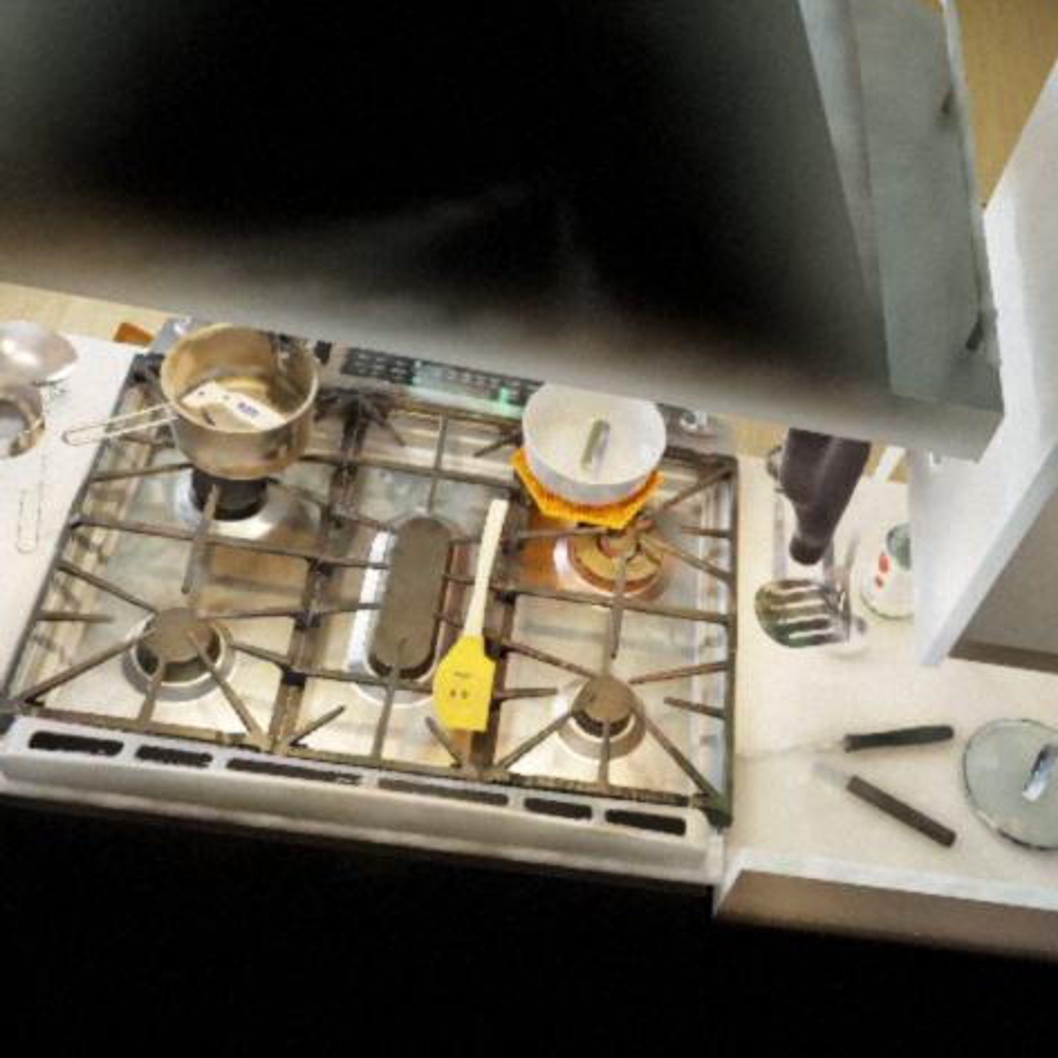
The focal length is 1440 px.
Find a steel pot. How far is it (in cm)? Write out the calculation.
Location: (220, 353)
Endpoints: (181, 454), (208, 325)
Apparent size = sqrt((208 - 181)^2 + (454 - 325)^2) = 132 px
True size ≈ 15.5 cm
Depth = focal length * true size / apparent size = 1440 * 15.5 / 132 = 169.1 cm
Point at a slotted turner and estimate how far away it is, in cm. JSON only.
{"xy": [772, 626], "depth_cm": 129.7}
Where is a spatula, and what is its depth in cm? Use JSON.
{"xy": [451, 682], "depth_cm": 159.3}
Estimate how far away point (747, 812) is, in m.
1.64
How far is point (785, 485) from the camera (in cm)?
121.3
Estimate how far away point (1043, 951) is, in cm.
162.4
